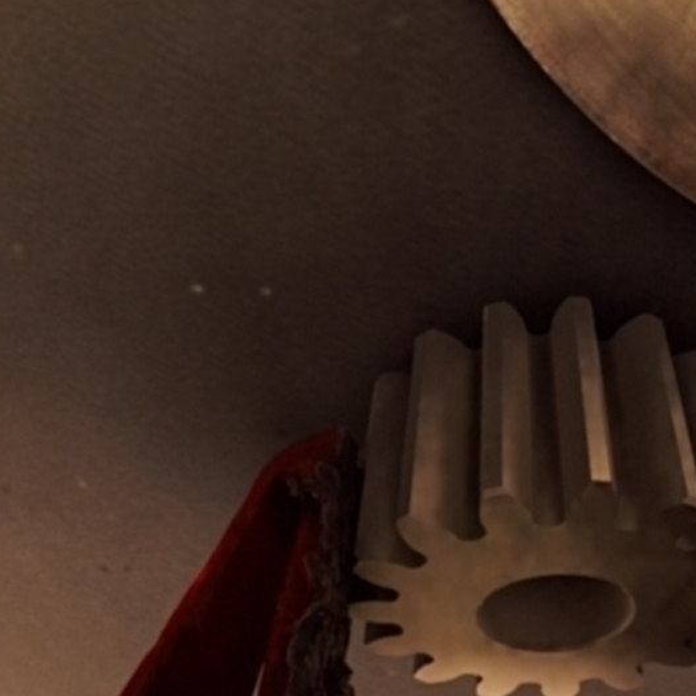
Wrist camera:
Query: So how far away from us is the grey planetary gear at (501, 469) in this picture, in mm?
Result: 71 mm
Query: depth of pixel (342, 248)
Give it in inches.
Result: 3.6 in
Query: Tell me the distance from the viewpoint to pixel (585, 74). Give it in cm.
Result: 6.7 cm
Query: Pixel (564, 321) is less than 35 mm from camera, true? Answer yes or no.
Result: No
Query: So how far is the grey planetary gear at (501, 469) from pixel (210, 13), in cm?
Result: 4.9 cm
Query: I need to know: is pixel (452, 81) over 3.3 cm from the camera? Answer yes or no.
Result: Yes
